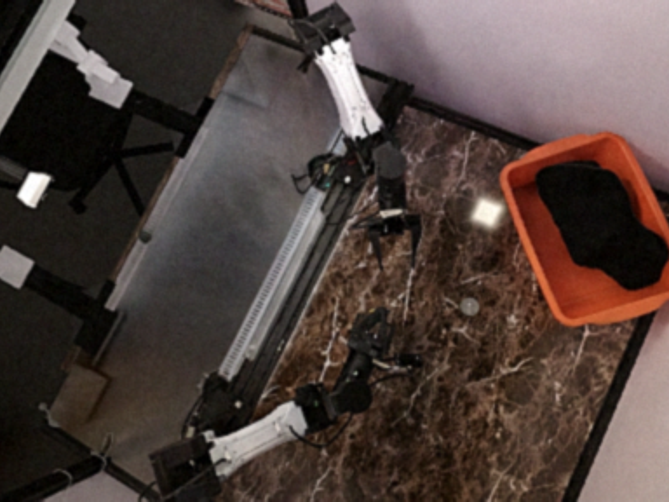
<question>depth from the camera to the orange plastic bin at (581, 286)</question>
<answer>103.8 cm</answer>
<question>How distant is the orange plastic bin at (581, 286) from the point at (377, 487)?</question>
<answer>66.3 cm</answer>
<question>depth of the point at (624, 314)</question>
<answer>92.0 cm</answer>
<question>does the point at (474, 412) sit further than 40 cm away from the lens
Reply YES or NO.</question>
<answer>YES</answer>
